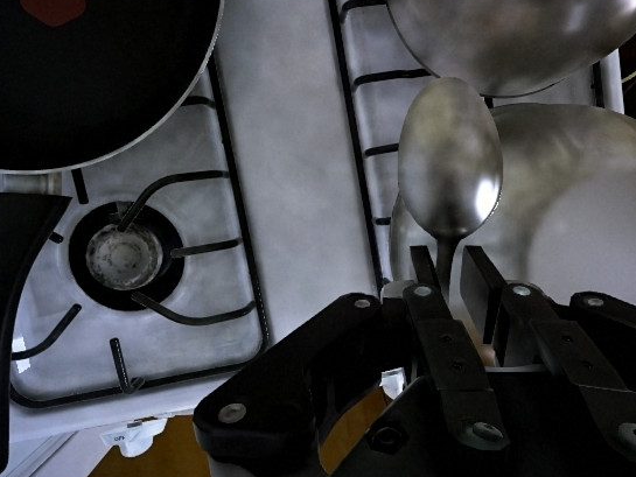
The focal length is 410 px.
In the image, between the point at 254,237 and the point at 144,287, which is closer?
the point at 254,237

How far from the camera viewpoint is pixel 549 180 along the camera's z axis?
19.8 centimetres

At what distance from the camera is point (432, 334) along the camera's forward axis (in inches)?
3.71

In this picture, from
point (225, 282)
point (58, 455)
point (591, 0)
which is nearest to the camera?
point (591, 0)

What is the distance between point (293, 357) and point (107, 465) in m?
1.644

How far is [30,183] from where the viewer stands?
0.998ft

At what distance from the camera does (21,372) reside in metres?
0.405

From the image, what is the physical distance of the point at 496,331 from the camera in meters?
0.122

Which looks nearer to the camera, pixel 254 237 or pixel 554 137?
pixel 554 137

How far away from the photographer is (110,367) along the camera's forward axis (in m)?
0.410

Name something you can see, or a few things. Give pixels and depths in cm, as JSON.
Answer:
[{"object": "knob", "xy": [137, 434], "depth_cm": 43.6}, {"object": "stove grate", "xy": [140, 380], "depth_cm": 38.2}, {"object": "silver spoon", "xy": [434, 154], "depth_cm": 14.7}]

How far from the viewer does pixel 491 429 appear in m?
0.067

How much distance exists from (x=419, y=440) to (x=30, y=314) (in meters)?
0.433

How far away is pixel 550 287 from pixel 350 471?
0.557 ft

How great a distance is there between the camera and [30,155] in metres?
0.314

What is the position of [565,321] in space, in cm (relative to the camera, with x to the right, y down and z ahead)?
(6.0, 2.0, 9.5)

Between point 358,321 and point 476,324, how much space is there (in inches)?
2.21

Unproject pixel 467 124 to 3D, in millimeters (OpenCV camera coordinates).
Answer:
(56, -43, 148)
